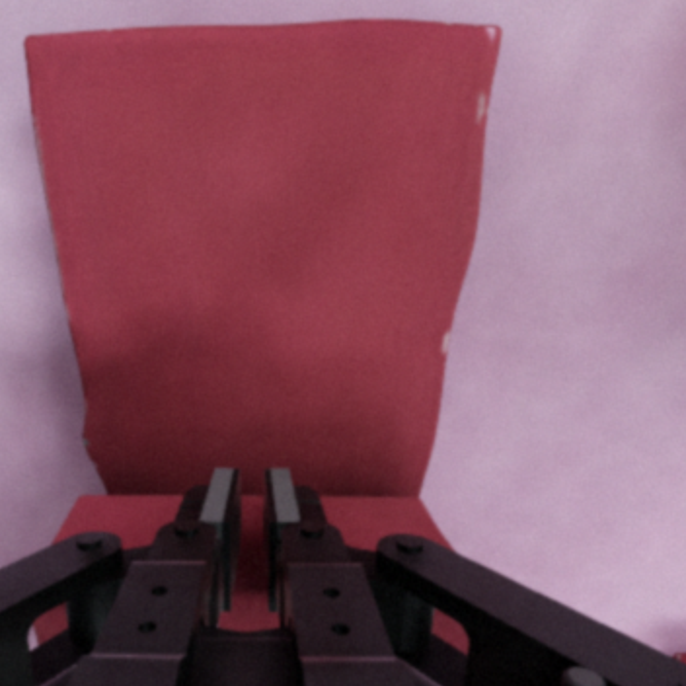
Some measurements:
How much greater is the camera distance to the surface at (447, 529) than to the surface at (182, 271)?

Seen from the camera, the surface at (447, 529) lies further off than the surface at (182, 271) by about 11.0 cm.

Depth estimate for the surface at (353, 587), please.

From where the picture was taken, the surface at (353, 587) is about 8.4 cm away.

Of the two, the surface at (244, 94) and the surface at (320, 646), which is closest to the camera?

Between the surface at (244, 94) and the surface at (320, 646), the lens is nearest to the surface at (320, 646).

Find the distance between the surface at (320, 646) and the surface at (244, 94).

distance from the surface at (320, 646) to the surface at (244, 94) is roughly 13.5 cm

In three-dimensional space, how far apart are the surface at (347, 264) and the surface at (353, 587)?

Straight-line distance, the surface at (347, 264) to the surface at (353, 587): 10.8 cm.

